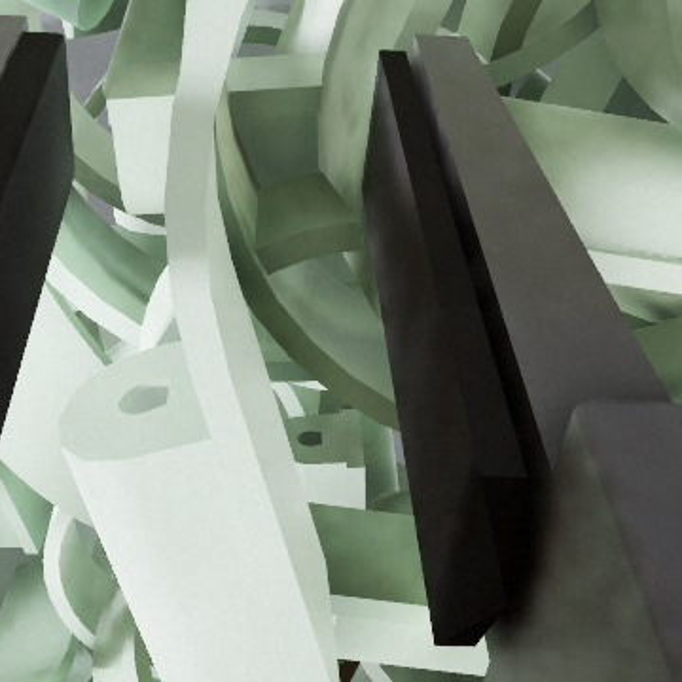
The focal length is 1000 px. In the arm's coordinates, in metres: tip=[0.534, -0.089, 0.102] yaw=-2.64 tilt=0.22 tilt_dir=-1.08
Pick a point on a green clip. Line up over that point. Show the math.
Green clip: at (88, 582)
Where the gripper would land: (229, 6)
Offset right in the image ≈ -0.028 m
Offset up in the image ≈ -0.125 m
Image right, in the arm's axes = (cos(yaw), sin(yaw)) = (cos(-2.64), sin(-2.64)) = (-0.877, -0.481)
Image up, in the arm's axes = (-sin(yaw), cos(yaw)) = (0.481, -0.877)
Move = offset right * image right + offset up * image up = -0.028 * (-0.877, -0.481) + (-0.125) * (0.481, -0.877) = (-0.036, 0.123) m
Goal = tip + move = (0.534, -0.089) + (-0.036, 0.123) = (0.498, 0.034) m
Length of the move = sqrt((-0.036)^2 + 0.123^2) = 0.128 m
Lined up to begin with (within 0.02 m)? 0.128 >= 0.02, so no
